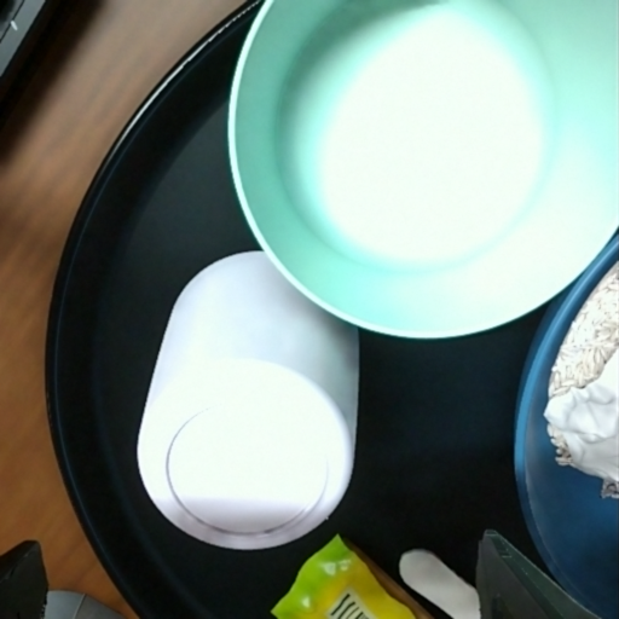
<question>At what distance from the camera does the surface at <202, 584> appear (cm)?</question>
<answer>That's 27.2 cm.</answer>
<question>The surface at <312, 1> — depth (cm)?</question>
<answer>Its depth is about 17.4 cm.</answer>
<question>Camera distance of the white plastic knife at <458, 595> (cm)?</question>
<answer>Somewhere near 26.8 cm.</answer>
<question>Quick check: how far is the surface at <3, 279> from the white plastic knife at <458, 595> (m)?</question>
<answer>Approximately 0.238 m.</answer>
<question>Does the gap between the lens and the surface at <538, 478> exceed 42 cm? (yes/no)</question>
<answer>No.</answer>
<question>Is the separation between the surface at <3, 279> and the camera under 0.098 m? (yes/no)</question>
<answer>No.</answer>
